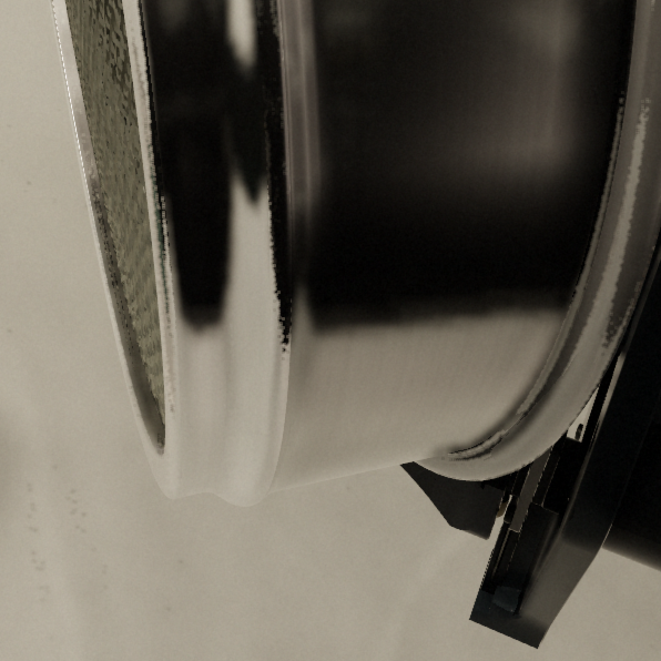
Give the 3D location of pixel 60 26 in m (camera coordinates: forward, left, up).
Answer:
(0.247, 0.066, 0.075)

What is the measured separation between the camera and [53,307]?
1.290 feet

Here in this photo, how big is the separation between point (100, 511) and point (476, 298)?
265 mm

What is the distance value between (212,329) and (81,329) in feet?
0.987

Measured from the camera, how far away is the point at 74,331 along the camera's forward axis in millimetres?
390

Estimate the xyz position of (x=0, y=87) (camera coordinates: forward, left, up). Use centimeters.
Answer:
(46.0, 15.0, 11.0)

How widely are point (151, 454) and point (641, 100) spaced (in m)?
0.104

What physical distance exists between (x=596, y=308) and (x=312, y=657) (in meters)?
0.263

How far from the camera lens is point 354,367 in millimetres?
111

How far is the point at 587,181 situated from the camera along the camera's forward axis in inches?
3.95

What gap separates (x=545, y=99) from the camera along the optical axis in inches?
3.66

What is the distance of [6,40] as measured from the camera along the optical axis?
482mm

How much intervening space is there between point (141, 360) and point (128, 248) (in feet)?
0.135

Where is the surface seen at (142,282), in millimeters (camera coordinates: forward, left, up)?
(157, 28, 8)

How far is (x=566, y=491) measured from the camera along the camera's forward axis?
0.239 meters

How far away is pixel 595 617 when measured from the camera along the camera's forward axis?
1.332 feet

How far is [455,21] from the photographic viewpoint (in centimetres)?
8.6
